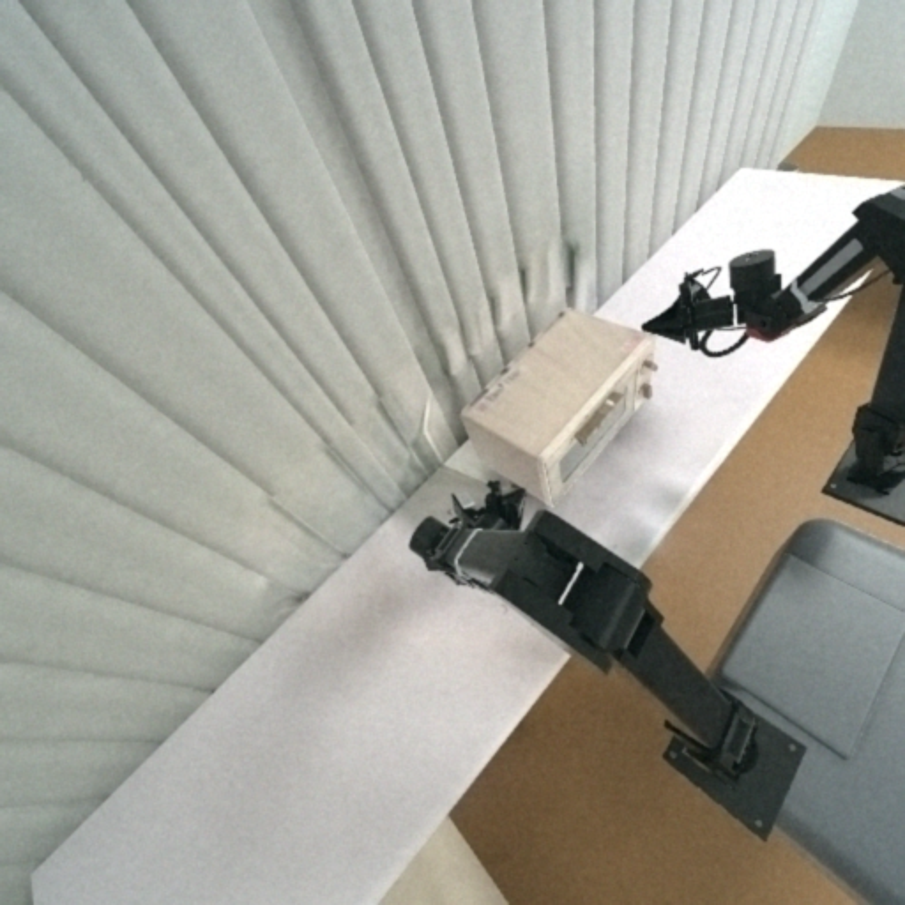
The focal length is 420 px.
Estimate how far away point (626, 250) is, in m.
1.161
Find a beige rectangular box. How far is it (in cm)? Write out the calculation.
Location: (554, 416)
Edge pixels: (496, 470), (625, 326)
Span in the image = √((625 - 496)² + (470 - 326)²) = 193 px
Actual span ≈ 38.9 cm
Depth = focal length · actual span / span in the image = 420 · 38.9 / 193 = 84.7 cm
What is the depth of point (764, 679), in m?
0.677
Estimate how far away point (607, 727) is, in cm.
125.5
